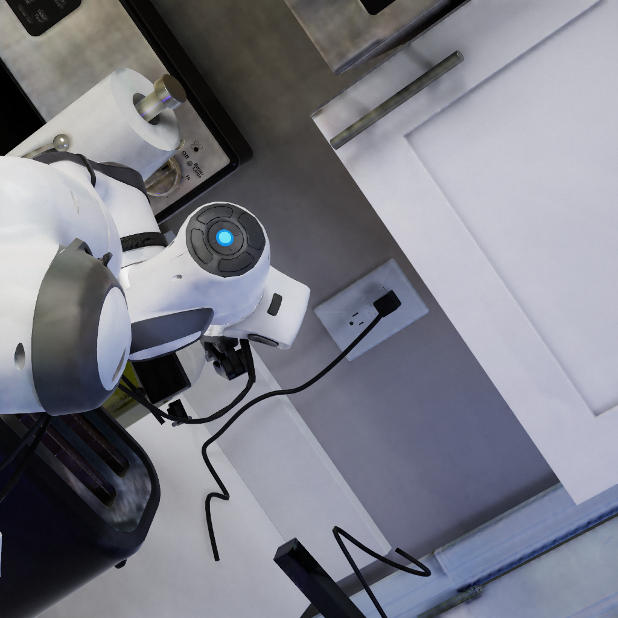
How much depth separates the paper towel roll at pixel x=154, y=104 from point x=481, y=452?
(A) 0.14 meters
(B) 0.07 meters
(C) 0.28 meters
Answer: (C)
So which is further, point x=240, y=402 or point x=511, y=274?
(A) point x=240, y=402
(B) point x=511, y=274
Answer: (A)
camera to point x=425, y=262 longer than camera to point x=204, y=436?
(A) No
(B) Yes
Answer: (A)
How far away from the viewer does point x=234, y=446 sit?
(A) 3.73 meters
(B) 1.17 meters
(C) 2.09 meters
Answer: (C)
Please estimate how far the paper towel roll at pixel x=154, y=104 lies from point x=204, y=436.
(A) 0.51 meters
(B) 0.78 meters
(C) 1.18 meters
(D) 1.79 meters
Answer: (A)
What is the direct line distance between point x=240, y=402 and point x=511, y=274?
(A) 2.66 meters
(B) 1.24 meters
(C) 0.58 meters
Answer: (C)
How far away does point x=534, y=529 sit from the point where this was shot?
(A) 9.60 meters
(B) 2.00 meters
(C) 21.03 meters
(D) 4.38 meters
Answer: (B)
